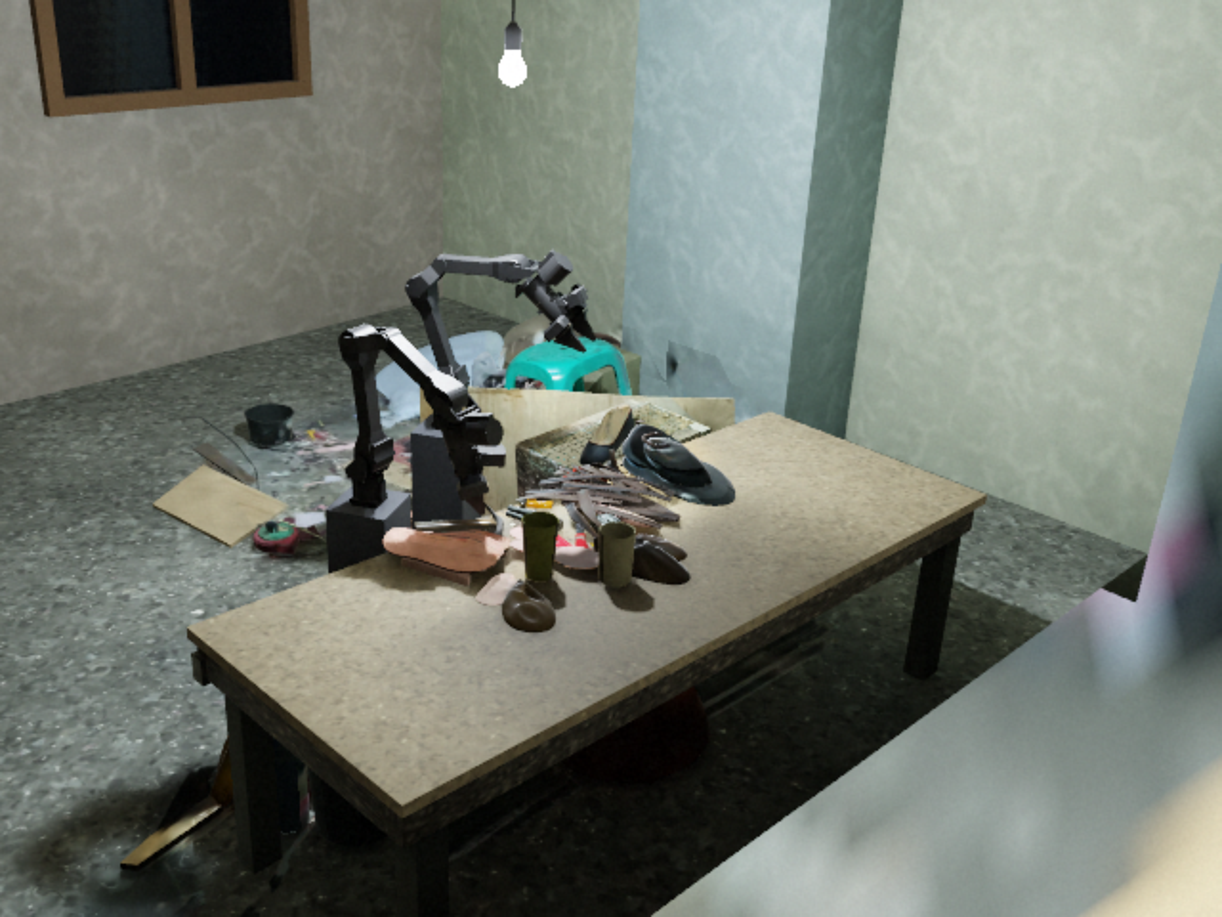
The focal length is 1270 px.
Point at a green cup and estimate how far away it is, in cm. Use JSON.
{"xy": [541, 553], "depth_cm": 249.9}
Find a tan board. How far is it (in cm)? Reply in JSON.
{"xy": [210, 495], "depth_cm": 402.0}
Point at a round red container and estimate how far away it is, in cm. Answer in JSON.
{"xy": [272, 530], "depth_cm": 372.3}
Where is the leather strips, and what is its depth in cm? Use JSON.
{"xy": [646, 514], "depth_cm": 279.3}
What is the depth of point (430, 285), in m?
3.084
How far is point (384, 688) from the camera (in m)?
2.179
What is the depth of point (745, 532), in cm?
277.6
